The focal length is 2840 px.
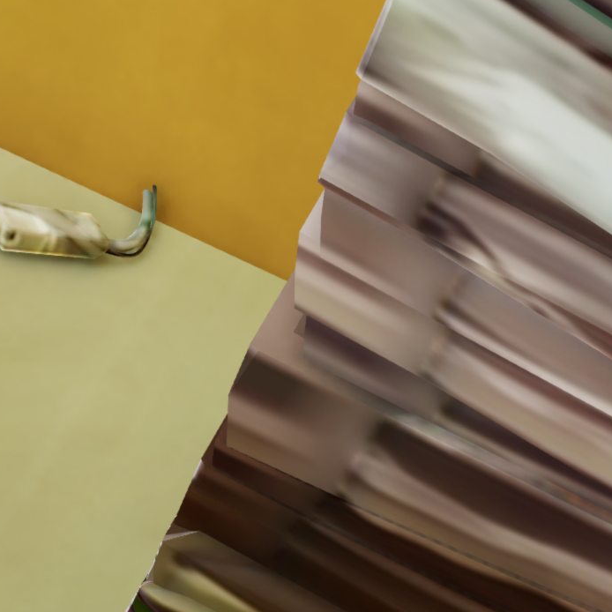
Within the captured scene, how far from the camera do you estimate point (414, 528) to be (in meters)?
0.708

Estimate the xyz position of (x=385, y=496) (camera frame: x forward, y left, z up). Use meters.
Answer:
(0.706, -0.020, -0.048)

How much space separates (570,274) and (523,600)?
0.096m

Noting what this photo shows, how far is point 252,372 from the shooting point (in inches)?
27.54

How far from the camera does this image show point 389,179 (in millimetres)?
660

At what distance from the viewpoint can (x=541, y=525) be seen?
70.0 centimetres

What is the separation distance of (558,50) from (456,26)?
23 millimetres

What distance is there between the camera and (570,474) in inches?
27.50

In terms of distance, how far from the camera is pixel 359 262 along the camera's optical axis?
26.76 inches

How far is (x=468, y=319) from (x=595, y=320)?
0.034m

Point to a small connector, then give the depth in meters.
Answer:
(25, 230), 1.094 meters

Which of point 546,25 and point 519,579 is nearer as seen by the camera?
point 546,25

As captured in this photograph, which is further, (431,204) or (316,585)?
(316,585)

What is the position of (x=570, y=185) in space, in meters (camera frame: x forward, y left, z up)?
(0.620, -0.058, 0.026)

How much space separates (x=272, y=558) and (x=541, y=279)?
11.1cm

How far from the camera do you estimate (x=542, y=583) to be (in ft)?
2.320

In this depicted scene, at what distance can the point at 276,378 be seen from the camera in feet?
2.293

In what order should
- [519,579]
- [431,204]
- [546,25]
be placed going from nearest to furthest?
[546,25] → [431,204] → [519,579]
